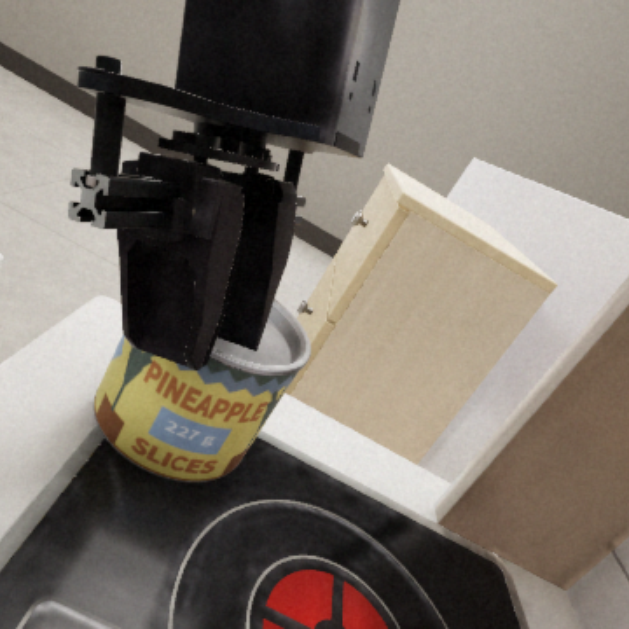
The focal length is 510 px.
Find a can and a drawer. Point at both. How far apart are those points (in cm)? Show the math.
Can: at (217, 411), depth ≈ 16.4 cm
Drawer: at (350, 285), depth ≈ 62.1 cm
Gap in the image plane ≈ 11.3 cm
Depth gap = 62.1 - 16.4 = 45.7 cm
Total distance = sqrt(gap in the image plane^2 + depth gap^2) = sqrt(11.3^2 + 45.7^2) = 47.1 cm
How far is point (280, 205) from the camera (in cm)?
15.0
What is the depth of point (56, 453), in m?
0.171
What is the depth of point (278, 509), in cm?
19.1
